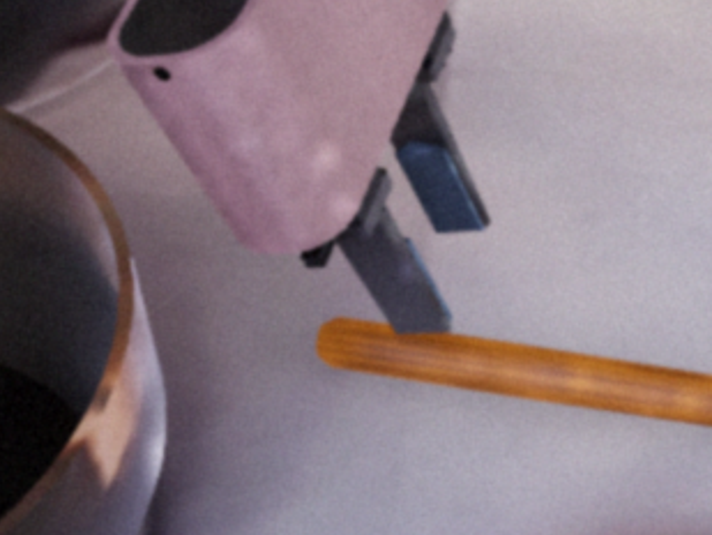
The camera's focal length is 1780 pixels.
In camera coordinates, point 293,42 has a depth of 546mm.
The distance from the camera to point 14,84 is 813mm.
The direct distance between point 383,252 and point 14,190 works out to 153mm.
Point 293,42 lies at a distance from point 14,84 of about 297mm.
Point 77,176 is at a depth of 642mm.
